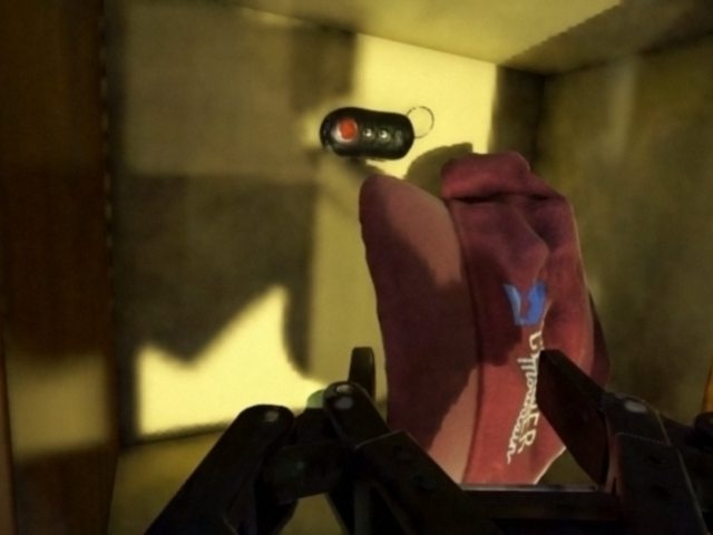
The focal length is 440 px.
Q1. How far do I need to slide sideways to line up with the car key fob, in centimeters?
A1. Left by 1.4 cm.

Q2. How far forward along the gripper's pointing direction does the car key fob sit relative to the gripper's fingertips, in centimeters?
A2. 15.6 cm.

